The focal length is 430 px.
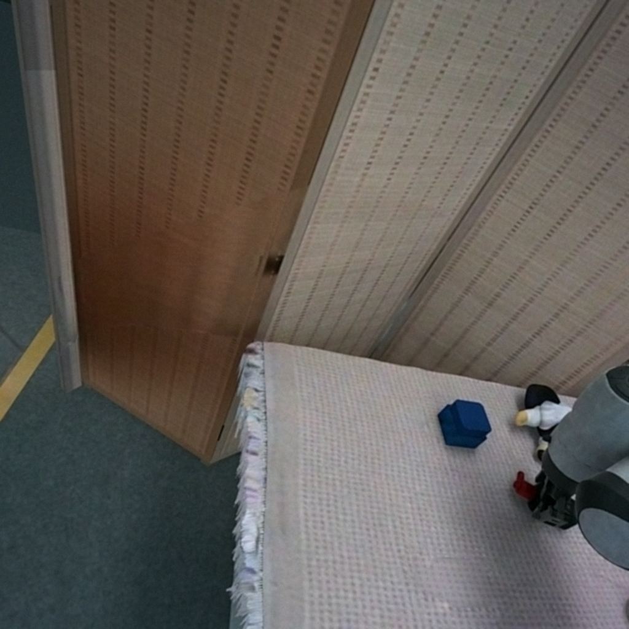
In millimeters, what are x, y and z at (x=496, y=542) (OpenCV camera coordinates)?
(282, 353, 670)

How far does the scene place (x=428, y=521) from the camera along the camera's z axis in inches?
25.92

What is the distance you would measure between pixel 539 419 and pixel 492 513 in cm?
22.4

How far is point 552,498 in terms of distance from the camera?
0.669m

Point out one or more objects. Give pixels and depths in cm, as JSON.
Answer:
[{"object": "blue toy block", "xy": [463, 428], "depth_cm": 73.6}]

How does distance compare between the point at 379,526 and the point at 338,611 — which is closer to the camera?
the point at 338,611

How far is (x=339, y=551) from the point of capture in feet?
1.924

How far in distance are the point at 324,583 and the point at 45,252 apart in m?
0.926

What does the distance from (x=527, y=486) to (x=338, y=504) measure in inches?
13.04

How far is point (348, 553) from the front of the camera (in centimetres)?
58.8

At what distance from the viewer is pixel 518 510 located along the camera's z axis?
0.724m

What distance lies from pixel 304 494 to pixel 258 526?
0.267ft

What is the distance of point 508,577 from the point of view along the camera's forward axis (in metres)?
0.638

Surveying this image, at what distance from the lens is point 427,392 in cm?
84.4

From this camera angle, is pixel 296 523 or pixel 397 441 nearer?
pixel 296 523

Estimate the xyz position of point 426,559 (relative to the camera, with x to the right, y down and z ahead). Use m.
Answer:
(0.160, 0.350, 0.617)

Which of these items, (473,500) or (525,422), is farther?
(525,422)

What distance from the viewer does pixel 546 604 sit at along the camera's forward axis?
0.628 m
